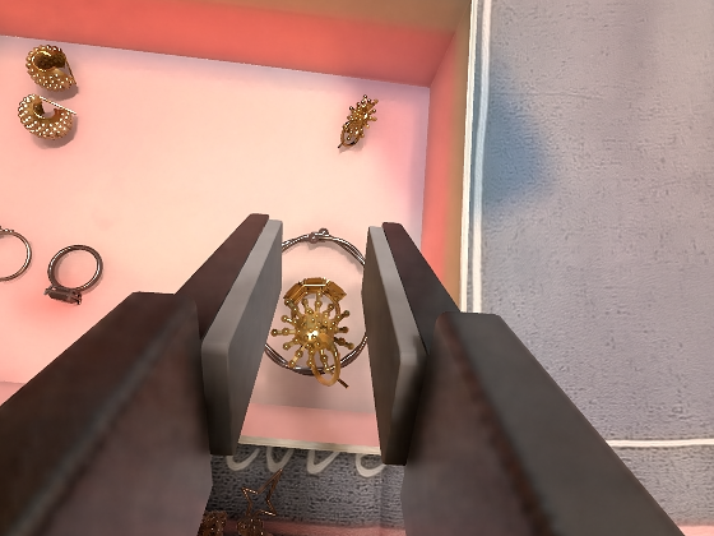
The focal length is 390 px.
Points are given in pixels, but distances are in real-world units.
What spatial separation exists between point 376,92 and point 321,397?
136 millimetres

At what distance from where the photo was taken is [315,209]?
166 mm

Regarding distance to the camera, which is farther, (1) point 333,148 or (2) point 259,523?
(1) point 333,148

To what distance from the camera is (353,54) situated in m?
0.17

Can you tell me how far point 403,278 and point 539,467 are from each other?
39 millimetres

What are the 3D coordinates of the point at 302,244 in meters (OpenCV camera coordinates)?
(-0.023, -0.010, 0.162)

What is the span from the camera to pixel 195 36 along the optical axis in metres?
0.16

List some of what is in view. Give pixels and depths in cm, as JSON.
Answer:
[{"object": "gold beaded earring", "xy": [58, 126], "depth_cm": 15.0}, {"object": "spiky gold jewelry", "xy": [314, 335], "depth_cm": 8.8}, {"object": "twisted bangle", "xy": [310, 238], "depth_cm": 15.5}, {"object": "small gold earring", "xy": [54, 58], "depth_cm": 15.8}]

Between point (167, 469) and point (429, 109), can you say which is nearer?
point (167, 469)

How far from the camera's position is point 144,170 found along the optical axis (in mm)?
159

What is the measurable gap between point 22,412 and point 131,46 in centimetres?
19.5

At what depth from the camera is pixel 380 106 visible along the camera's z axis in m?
0.18

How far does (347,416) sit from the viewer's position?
5.58 inches

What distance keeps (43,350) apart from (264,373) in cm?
8.5

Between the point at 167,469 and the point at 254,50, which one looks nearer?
the point at 167,469

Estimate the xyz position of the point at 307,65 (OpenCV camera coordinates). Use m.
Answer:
(-0.022, -0.090, 0.173)

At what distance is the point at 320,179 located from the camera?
0.17m

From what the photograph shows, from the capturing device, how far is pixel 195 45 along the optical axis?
0.16 meters
